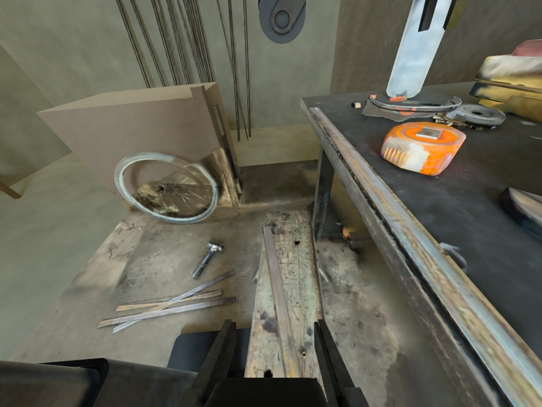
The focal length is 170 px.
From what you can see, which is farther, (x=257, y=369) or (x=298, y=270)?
(x=298, y=270)

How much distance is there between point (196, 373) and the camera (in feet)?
1.331

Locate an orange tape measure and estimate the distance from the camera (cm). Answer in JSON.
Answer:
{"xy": [428, 155], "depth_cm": 20.2}

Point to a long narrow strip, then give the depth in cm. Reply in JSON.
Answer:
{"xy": [502, 345], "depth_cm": 9.6}

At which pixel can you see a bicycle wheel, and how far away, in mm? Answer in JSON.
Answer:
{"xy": [121, 164], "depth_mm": 1022}

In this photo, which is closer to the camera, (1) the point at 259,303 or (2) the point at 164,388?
(2) the point at 164,388

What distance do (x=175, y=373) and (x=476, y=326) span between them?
44.0cm

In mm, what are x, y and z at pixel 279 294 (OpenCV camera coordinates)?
(26, 226, 430)

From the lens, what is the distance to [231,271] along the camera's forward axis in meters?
1.067

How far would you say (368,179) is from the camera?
0.218 metres

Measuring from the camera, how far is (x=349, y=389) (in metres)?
0.066

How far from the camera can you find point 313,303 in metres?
0.408

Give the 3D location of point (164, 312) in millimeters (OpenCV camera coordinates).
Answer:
(-554, 576, 949)

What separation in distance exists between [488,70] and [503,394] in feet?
1.980

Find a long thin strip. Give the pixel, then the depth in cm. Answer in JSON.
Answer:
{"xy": [288, 345], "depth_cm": 35.6}

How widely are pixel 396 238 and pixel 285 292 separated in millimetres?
347

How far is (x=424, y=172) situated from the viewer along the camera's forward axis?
214 mm

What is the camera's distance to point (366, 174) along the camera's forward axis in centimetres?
22.6

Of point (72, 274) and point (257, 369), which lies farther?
point (72, 274)

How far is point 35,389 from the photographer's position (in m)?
0.161

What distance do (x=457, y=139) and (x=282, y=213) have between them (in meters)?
0.490
